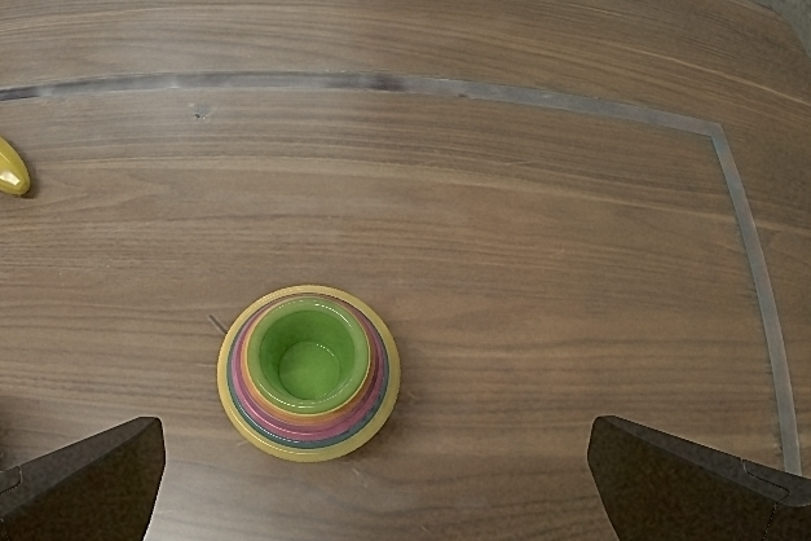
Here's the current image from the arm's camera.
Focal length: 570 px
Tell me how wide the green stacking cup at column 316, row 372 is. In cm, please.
roughly 5.1 cm
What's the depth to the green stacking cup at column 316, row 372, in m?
roughly 0.264 m
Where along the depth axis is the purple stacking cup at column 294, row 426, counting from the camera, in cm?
roughly 24.0 cm
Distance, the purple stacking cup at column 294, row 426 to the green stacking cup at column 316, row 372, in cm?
roughly 3.3 cm
